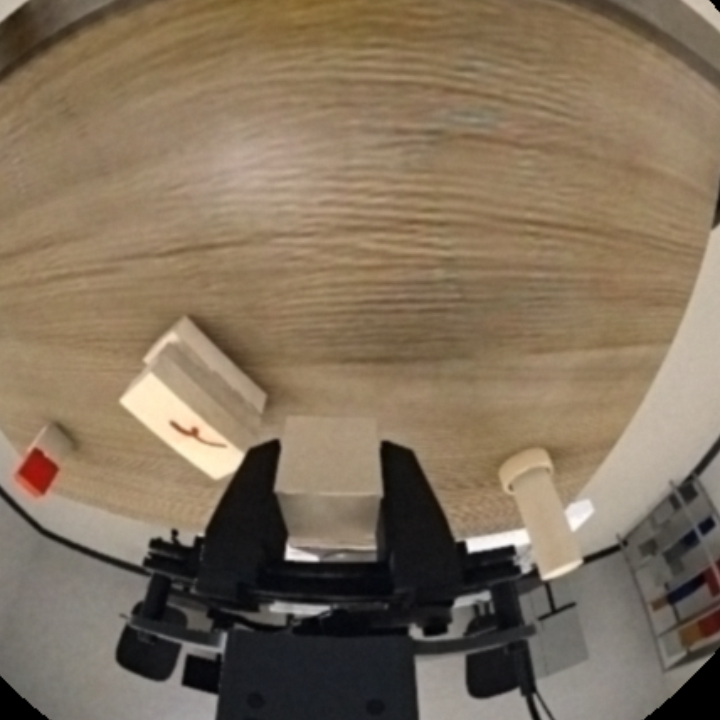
Question: Measure the gap from the fingertips to the red cube seen at (x=32, y=476). [cm] Format: JSON
Answer: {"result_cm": 25.9}

